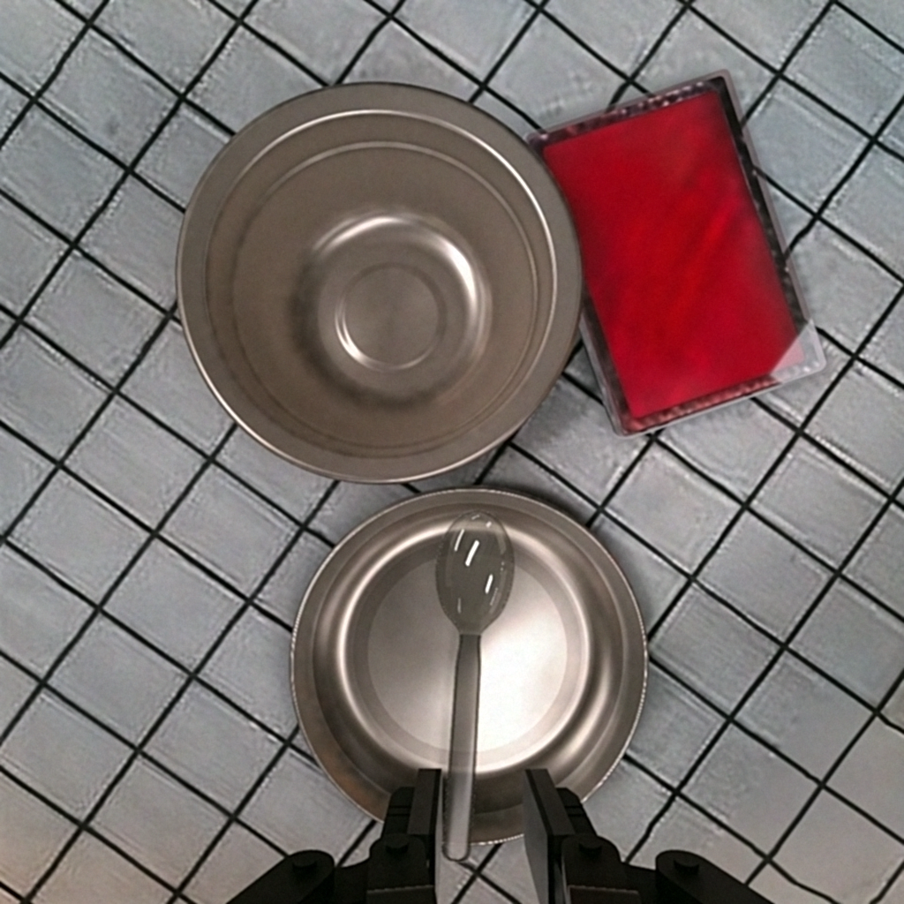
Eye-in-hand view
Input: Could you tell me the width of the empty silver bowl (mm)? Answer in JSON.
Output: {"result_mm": 135}
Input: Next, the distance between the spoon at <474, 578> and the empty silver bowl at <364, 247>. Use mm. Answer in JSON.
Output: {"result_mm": 142}
